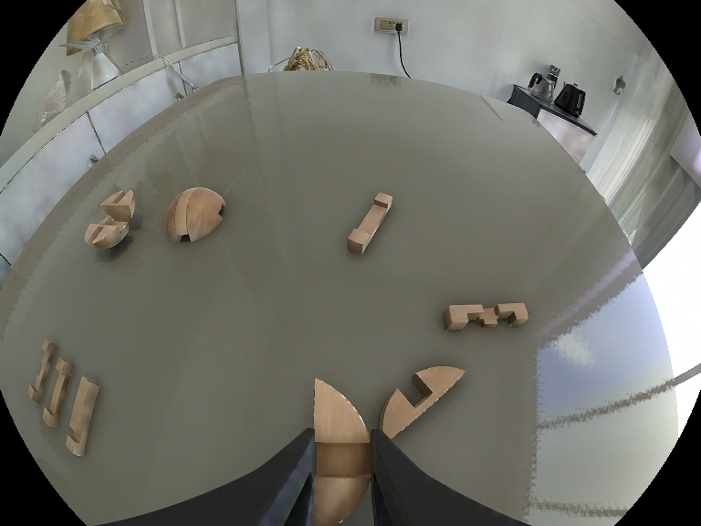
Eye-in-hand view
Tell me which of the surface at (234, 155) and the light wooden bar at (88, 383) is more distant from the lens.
surface at (234, 155)

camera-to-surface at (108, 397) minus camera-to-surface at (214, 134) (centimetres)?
-19.8

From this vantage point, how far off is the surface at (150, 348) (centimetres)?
12.1

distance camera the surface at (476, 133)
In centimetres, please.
31.7

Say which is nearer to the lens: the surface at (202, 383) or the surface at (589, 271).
surface at (202, 383)

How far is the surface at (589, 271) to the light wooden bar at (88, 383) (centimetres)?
40.8

